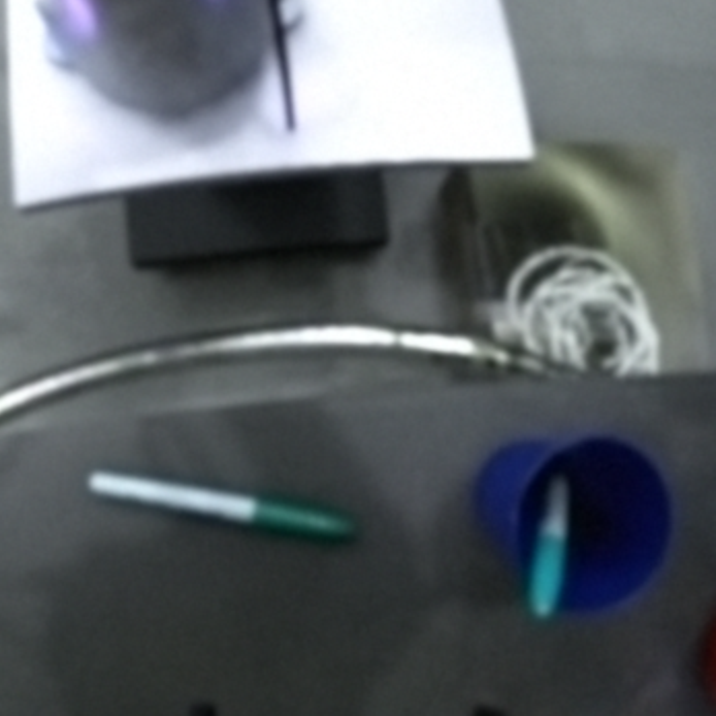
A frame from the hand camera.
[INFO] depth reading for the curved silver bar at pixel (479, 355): 49.3cm
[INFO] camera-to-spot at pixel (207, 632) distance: 37.2cm
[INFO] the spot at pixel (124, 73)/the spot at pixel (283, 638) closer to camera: the spot at pixel (283, 638)
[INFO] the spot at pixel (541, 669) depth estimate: 38.4cm
